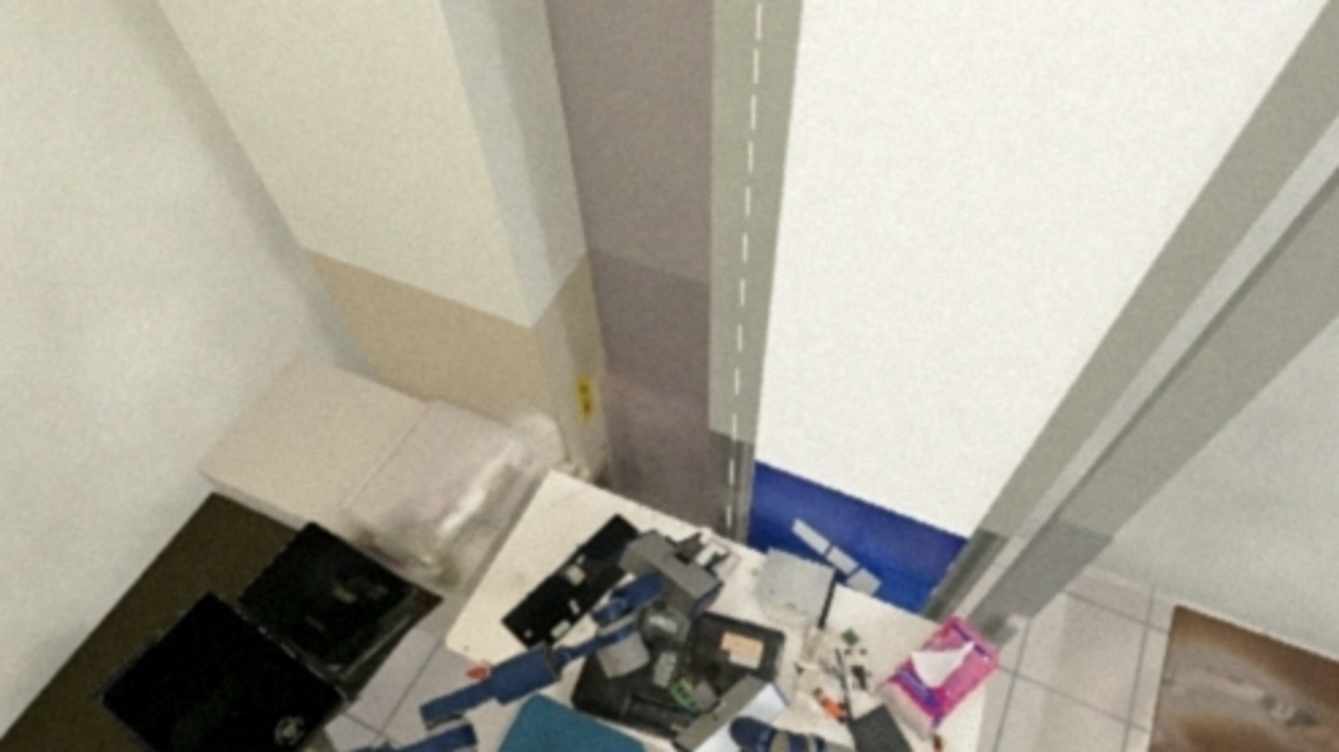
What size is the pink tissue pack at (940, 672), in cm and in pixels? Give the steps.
Actual span: about 18.5 cm
Edge pixels: (898, 715), (979, 634)
Span in pixels = sqrt((979 - 898)^2 + (715 - 634)^2) = 115 px
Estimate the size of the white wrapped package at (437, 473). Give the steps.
Actual span: about 33.5 cm
Edge pixels: (388, 543), (478, 416)
Span in pixels = sqrt((478 - 388)^2 + (543 - 416)^2) = 156 px
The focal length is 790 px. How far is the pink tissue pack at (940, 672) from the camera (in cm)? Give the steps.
Distance from the camera = focal length * actual span / span in pixels = 790 * 18.5 / 115 = 127.1 cm
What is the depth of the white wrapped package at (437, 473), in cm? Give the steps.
Distance from the camera = focal length * actual span / span in pixels = 790 * 33.5 / 156 = 169.6 cm
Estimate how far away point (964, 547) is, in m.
1.21
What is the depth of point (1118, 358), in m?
0.80
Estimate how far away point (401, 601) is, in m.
1.55
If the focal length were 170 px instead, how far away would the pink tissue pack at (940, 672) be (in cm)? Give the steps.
Distance from the camera = focal length * actual span / span in pixels = 170 * 18.5 / 115 = 27.3 cm
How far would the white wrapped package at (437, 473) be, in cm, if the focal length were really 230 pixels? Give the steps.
Distance from the camera = focal length * actual span / span in pixels = 230 * 33.5 / 156 = 49.4 cm
